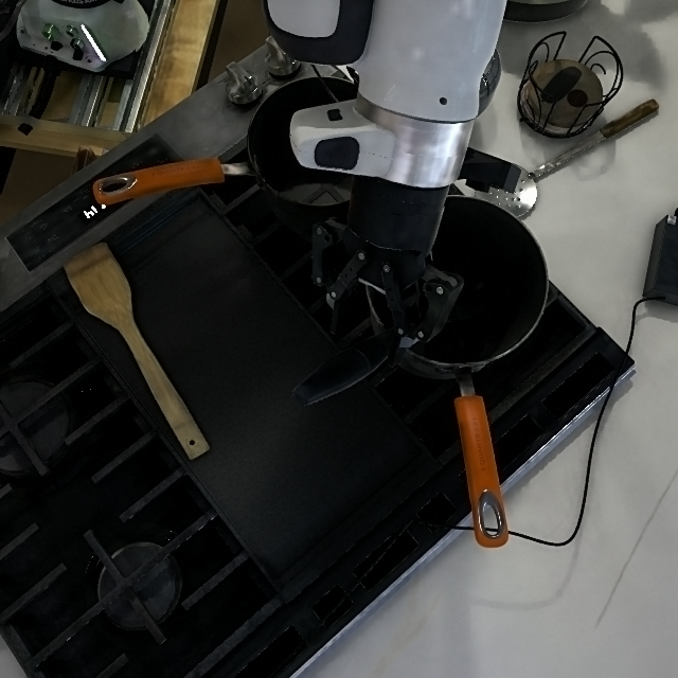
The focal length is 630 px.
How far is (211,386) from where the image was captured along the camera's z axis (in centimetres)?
76.3

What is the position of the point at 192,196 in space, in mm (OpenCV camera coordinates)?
(-193, -188, 830)

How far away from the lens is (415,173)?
449 mm

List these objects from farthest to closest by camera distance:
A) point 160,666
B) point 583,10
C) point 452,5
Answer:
1. point 583,10
2. point 160,666
3. point 452,5

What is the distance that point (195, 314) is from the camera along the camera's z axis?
788mm

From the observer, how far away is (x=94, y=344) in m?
0.775

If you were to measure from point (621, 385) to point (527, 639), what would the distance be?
321mm

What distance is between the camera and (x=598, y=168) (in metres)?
0.872

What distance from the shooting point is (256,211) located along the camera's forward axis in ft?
2.879

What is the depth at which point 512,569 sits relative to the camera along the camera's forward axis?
0.734 m

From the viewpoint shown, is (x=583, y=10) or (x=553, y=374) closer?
(x=553, y=374)

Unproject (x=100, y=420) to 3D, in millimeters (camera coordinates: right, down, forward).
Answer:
(-283, 96, 747)

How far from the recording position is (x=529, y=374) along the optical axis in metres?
0.796

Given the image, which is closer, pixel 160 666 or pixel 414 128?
pixel 414 128

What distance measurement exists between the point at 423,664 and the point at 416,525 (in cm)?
15.2

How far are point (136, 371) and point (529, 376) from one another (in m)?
0.487

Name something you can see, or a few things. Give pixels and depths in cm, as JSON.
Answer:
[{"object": "black cooking spoon", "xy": [348, 363], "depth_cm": 55.1}, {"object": "griddle plate", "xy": [185, 280], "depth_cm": 80.0}, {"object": "stovetop", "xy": [27, 356], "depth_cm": 76.7}, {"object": "wooden spatula", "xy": [102, 279], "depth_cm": 79.1}]

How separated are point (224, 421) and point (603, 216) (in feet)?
1.868
